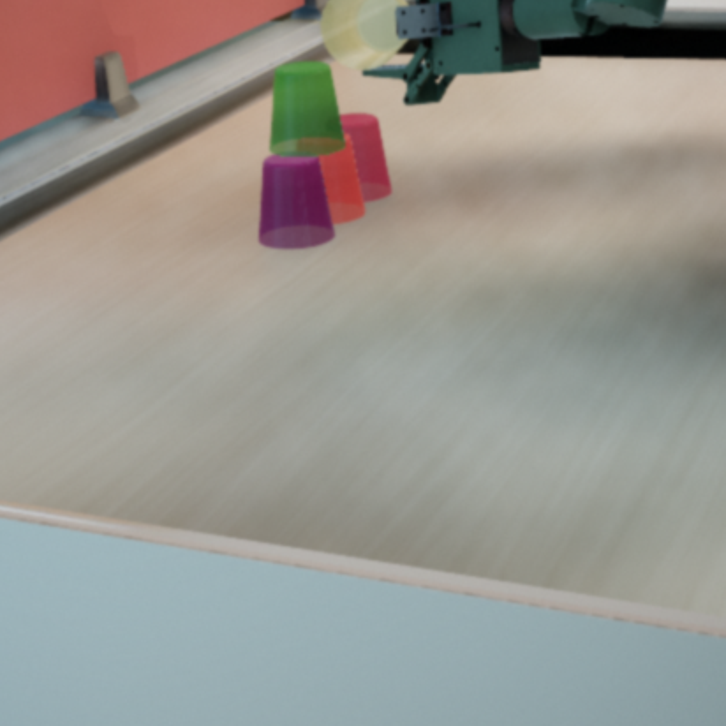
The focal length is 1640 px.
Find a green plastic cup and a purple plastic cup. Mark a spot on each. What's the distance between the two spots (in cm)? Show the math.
Green plastic cup: at (307, 122), depth ≈ 161.7 cm
Purple plastic cup: at (298, 187), depth ≈ 160.6 cm
Difference across the image ≈ 6.6 cm
Depth difference = 161.7 - 160.6 = 1.1 cm
Distance = sqrt(difference across the image^2 + depth difference^2) = sqrt(6.6^2 + 1.1^2) = 6.7 cm
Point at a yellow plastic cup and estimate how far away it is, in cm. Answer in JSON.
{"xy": [358, 27], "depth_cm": 154.8}
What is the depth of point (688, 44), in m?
2.91
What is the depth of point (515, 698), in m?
0.87
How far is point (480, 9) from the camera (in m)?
1.31
